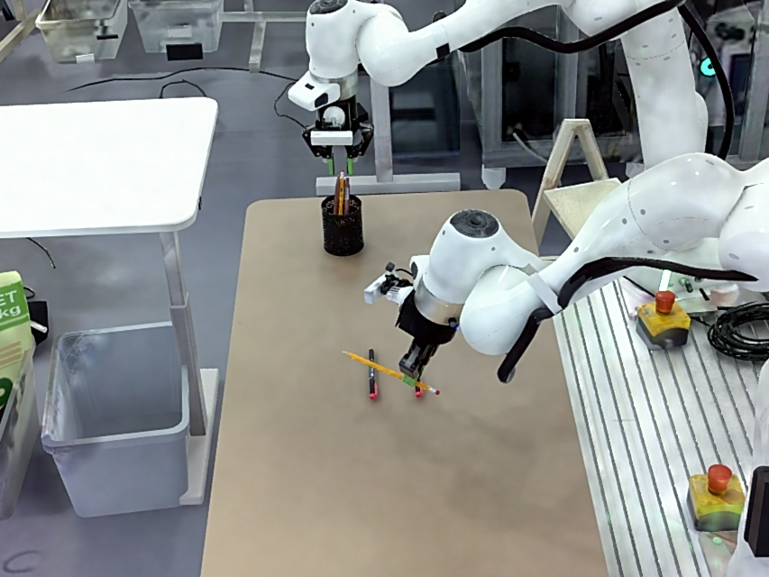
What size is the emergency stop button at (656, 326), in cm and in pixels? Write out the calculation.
Physical size: about 9.9 cm
Edge pixels: (640, 337), (684, 310)
Size in the image = sqrt((684 - 640)^2 + (337 - 310)^2) = 52 px
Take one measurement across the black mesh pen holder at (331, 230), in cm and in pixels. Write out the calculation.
Physical size: about 7.9 cm
Edge pixels: (322, 226), (362, 224)
Size in the image = sqrt((362 - 322)^2 + (226 - 224)^2) = 40 px
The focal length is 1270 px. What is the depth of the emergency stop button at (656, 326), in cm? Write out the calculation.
Depth = focal length * physical size / size in the image = 1270 * 9.9 / 52 = 241.8 cm
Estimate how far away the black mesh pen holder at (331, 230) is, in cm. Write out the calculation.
Depth = focal length * physical size / size in the image = 1270 * 7.9 / 40 = 250.8 cm
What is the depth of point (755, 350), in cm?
239.8
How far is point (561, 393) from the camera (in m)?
2.168
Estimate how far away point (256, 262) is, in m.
2.558
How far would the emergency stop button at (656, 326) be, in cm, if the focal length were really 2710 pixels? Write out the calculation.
Depth = focal length * physical size / size in the image = 2710 * 9.9 / 52 = 515.9 cm
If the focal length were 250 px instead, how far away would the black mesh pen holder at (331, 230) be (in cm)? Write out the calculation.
Depth = focal length * physical size / size in the image = 250 * 7.9 / 40 = 49.4 cm
